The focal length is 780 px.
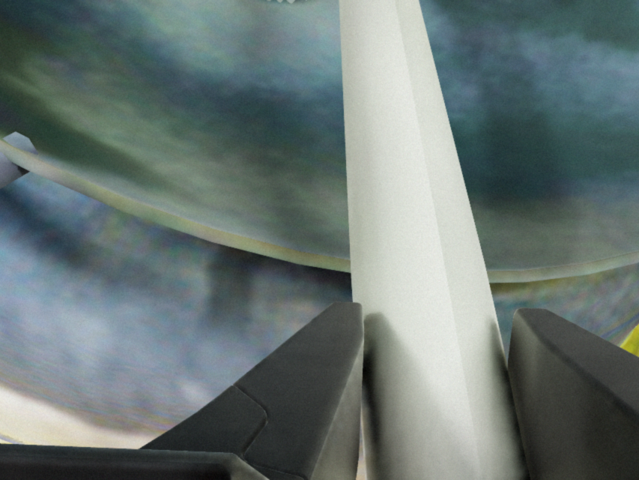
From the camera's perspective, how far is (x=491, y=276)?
183 mm

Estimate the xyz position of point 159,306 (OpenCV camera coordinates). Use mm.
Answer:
(-44, 18, 215)

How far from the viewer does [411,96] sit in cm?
14.3

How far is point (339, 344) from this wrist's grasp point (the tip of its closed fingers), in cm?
2.5

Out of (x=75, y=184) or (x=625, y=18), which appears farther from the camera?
(x=625, y=18)

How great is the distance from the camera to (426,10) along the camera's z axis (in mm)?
340

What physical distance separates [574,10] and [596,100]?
0.06 meters

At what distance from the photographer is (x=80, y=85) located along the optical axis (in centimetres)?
22.2

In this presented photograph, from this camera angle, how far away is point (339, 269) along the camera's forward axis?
0.560 feet

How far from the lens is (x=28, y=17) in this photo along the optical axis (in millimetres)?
236

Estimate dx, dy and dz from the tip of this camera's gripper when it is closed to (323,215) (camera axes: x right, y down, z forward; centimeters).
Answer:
(-1.3, -2.1, 9.7)

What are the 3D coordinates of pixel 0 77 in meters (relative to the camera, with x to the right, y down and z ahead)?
(-0.080, -0.041, 0.195)

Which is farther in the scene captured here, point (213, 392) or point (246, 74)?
point (246, 74)

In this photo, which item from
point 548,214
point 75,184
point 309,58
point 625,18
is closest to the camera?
point 75,184

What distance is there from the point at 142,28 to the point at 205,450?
9.33 inches

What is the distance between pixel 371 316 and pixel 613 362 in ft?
0.12

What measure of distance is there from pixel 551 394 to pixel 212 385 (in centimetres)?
15.2

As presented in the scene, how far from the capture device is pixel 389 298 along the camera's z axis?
0.364ft

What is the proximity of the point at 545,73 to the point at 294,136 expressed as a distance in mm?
118

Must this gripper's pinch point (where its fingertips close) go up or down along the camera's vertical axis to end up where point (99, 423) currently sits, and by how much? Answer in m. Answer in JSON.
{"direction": "down", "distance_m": 0.044}

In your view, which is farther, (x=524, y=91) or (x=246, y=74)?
(x=524, y=91)

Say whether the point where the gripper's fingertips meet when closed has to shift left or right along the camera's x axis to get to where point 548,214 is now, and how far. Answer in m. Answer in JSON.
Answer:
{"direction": "right", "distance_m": 0.054}

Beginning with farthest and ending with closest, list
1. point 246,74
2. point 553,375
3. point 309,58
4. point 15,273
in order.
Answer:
point 309,58 > point 246,74 > point 15,273 > point 553,375

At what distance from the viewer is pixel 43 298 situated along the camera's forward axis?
0.699 ft

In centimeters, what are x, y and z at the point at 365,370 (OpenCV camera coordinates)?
(0.6, 1.8, 10.8)

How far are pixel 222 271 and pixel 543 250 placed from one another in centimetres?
8.8

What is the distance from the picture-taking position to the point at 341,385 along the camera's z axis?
0.08 m
